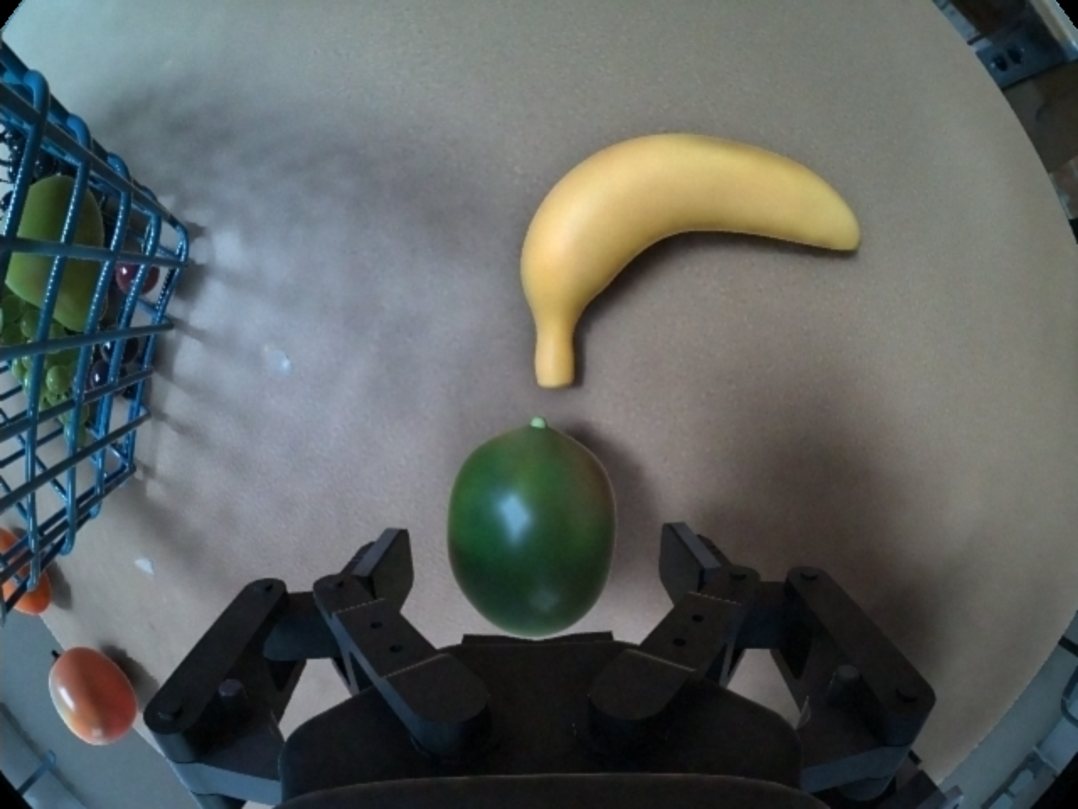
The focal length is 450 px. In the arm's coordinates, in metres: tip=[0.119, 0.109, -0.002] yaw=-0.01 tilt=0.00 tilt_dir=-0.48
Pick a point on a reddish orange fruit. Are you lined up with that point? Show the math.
Reddish orange fruit: pixel (108, 680)
Spot straight below the gripper: (534, 511)
Offset right in the picture ≈ -0.306 m
Offset up in the picture ≈ -0.141 m
Picture right, in the arm's axes = (cos(yaw), sin(yaw)) = (cos(-0.01), sin(-0.01)) = (1.000, -0.010)
Picture up, in the arm's axes = (-sin(yaw), cos(yaw)) = (0.010, 1.000)
Move = offset right * picture right + offset up * picture up = -0.306 * (1.000, -0.010) + (-0.141) * (0.010, 1.000) = (-0.307, -0.138) m
Target = tip + move = (0.119, 0.109) + (-0.307, -0.138) = (-0.188, -0.029) m
Length of the move = sqrt((-0.307)^2 + (-0.138)^2) = 0.337 m
Lined up (within 0.02 m)? 0.337 >= 0.02, so no
